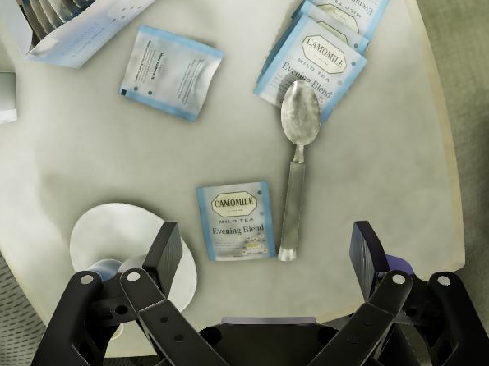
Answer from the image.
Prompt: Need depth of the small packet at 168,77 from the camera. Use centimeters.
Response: 25.2 centimetres

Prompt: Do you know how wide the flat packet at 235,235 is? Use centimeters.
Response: 6.5 centimetres

